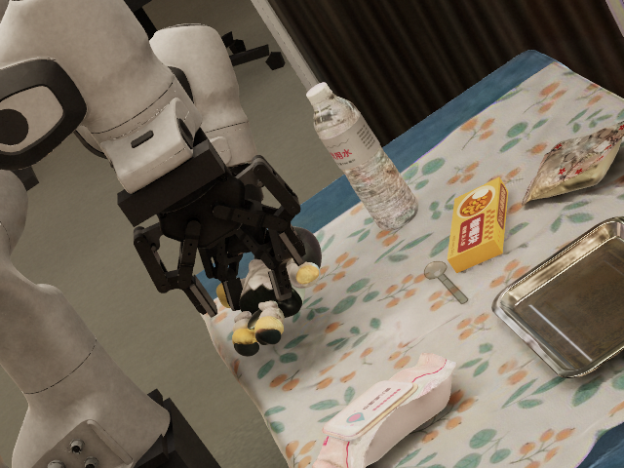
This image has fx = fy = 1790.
[INFO] real distance pixel <394, 299> to the spoon at <432, 269>: 0.06 m
[INFO] point-to-point distance the clear water bottle at <380, 185>–pixel <559, 85>: 0.31 m
[INFO] depth reading for the clear water bottle at <380, 185>: 2.29 m
